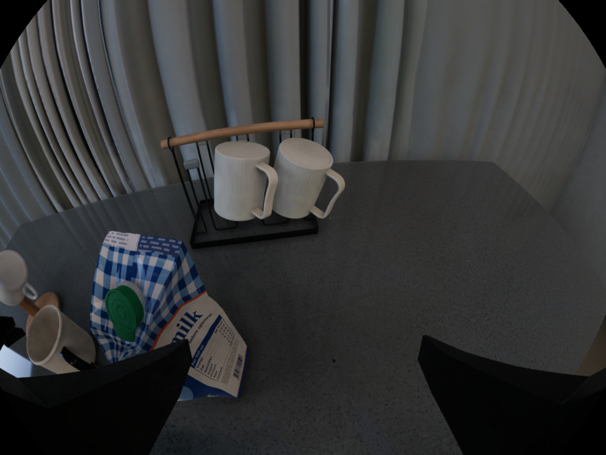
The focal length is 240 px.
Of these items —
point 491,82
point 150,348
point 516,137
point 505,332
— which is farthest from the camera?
point 516,137

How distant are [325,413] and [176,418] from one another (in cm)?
18.0

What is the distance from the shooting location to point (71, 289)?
11.76 inches

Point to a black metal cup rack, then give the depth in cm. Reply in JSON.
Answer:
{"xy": [218, 133], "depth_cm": 31.1}

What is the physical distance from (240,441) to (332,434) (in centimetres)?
10.3

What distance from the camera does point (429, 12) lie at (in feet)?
1.18

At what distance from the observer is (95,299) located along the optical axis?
108 millimetres

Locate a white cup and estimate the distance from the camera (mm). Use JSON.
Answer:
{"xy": [70, 354], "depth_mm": 157}

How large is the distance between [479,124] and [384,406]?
3.014 feet

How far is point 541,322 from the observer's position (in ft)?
0.79

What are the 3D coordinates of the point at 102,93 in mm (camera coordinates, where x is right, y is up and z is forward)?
(-467, 312, 341)

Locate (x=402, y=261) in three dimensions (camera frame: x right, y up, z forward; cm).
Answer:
(16.3, -5.6, 36.1)

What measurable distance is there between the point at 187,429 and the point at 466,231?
572 millimetres

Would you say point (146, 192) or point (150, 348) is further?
point (146, 192)

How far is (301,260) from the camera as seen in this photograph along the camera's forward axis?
367mm

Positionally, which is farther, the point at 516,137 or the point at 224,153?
the point at 516,137

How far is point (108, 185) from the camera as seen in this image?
1.660 feet

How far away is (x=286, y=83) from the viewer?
0.47 metres

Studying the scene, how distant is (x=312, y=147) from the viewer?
0.34 m
